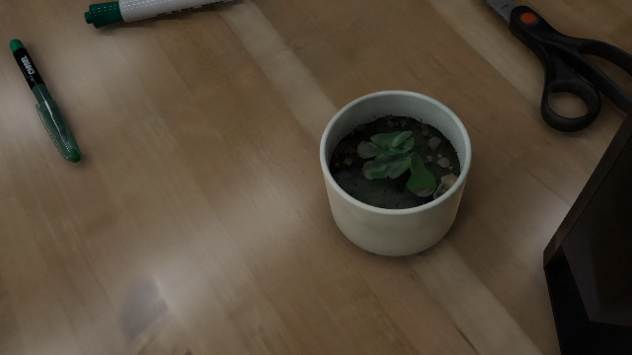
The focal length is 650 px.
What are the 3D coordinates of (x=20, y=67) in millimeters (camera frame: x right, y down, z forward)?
(-214, -80, 473)

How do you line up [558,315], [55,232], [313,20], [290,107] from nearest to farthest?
[558,315] → [55,232] → [290,107] → [313,20]

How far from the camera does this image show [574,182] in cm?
39.2

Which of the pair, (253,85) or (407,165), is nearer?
(407,165)

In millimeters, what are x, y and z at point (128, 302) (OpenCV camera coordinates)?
(-108, 72, 376)

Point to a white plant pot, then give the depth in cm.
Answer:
(399,157), 35.5 cm

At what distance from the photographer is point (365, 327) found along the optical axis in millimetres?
355

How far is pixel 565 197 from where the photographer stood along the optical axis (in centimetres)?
38.7

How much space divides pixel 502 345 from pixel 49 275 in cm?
26.2

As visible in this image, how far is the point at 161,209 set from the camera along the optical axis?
0.407m

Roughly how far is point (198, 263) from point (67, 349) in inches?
3.36

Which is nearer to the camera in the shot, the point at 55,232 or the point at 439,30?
the point at 55,232

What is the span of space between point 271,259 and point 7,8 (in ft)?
1.047

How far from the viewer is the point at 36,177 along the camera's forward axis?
1.409 feet

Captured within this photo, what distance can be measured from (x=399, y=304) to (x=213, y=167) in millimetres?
149

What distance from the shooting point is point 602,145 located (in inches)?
15.92

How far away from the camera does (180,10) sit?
1.623 ft

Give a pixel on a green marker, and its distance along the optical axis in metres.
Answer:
[34,79], 0.462 metres

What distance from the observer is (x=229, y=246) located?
1.277ft
